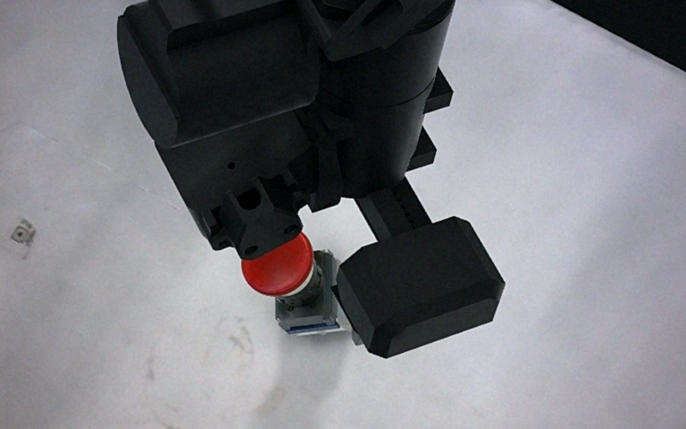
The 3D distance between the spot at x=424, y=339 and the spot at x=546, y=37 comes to 0.39 m.
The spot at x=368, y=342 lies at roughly 1.05 m from the camera.
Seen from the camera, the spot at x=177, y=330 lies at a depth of 1.41 m.
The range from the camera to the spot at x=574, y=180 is 1.37 m.
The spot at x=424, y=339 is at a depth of 1.05 m.
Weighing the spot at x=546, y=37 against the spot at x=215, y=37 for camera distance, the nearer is the spot at x=215, y=37.
